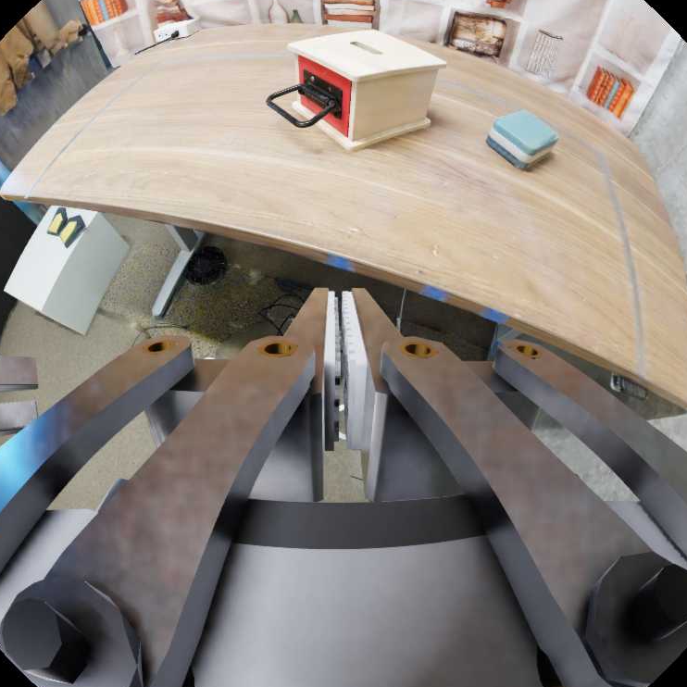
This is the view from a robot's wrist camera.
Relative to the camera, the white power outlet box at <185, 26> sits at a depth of 49 cm.
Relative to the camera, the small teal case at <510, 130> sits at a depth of 32 cm.
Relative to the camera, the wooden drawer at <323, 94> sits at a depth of 30 cm.
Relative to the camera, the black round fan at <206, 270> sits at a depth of 118 cm.
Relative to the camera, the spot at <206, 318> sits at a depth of 119 cm.
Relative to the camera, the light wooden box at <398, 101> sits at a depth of 31 cm.
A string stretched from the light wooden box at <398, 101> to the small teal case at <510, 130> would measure 16 cm.
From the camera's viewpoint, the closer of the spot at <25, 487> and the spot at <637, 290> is the spot at <25, 487>.
